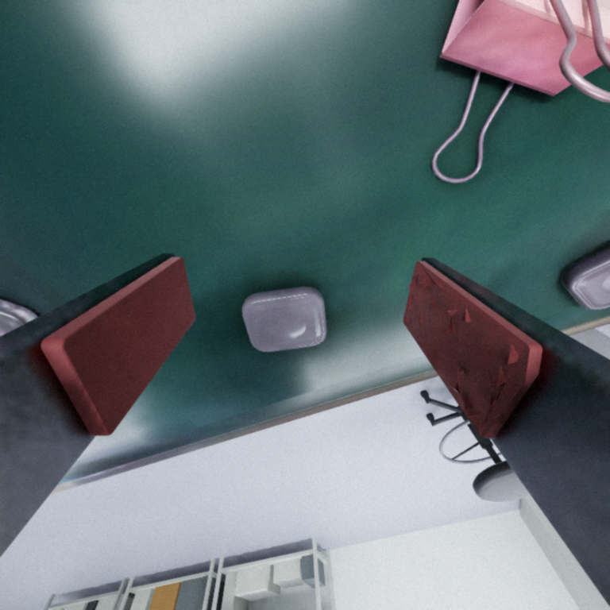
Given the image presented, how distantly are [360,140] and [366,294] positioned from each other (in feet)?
0.26

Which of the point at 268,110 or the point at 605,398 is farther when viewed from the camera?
the point at 268,110

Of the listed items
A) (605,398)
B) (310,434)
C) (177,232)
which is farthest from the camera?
(310,434)

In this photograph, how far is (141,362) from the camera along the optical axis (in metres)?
0.06

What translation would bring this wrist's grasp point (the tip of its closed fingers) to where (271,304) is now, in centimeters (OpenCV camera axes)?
(-1.7, 0.4, 6.2)

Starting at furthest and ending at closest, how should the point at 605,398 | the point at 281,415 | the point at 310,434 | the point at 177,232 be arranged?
the point at 310,434 → the point at 281,415 → the point at 177,232 → the point at 605,398

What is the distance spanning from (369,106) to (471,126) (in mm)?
47

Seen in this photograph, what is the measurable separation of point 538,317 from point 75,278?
286 millimetres

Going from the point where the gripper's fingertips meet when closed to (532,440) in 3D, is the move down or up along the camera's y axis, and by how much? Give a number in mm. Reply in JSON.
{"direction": "down", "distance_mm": 25}

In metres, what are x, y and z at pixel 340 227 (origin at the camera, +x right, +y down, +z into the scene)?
(0.018, -0.040, 0.131)

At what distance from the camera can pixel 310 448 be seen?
160.5 cm

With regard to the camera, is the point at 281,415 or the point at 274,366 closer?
the point at 274,366

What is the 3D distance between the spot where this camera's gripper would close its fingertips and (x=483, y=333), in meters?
0.05

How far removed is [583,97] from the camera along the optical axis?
10.8 centimetres

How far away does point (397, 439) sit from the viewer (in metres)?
1.61

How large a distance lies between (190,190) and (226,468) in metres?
1.98

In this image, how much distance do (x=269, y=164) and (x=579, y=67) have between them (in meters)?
0.12

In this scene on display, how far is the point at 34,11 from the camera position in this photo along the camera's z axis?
8.7 centimetres

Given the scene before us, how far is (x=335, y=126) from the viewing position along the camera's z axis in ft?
0.36

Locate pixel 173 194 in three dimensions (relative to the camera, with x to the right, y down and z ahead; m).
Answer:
(-0.062, -0.052, 0.119)

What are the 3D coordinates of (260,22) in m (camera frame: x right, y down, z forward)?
(-0.016, -0.102, 0.091)

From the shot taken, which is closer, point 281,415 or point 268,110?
point 268,110

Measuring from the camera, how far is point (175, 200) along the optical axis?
4.73 inches

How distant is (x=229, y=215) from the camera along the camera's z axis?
0.12 meters

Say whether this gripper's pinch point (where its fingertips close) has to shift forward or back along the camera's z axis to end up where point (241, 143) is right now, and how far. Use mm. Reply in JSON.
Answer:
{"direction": "forward", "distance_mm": 30}

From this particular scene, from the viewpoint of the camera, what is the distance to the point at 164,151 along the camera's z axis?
0.11 meters

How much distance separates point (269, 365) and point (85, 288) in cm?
11.7
